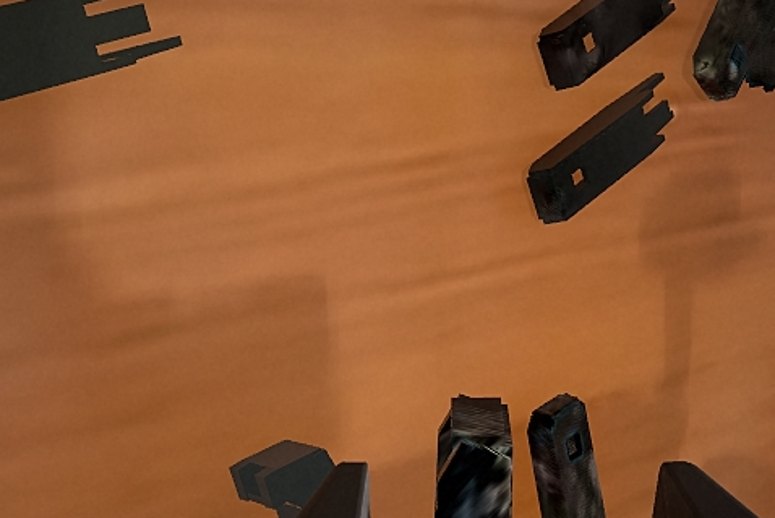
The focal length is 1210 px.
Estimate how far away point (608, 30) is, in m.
0.272
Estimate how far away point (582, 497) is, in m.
0.285
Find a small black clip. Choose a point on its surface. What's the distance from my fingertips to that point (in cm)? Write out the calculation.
Where the fingertips would meet: at (511, 512), depth: about 11.8 cm
Small black clip: at (556, 202), depth: about 26.8 cm
Ahead = object depth - fingertip depth = 26.8 - 11.8 = 15.0 cm
Right of the fingertips: about 2.1 cm
Down from the fingertips: about -5.2 cm
Straight-line distance = sqrt(ahead^2 + right^2 + down^2) = sqrt(15.0^2 + 2.1^2 + (-5.2)^2) = 16.0 cm
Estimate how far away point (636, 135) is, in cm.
28.4
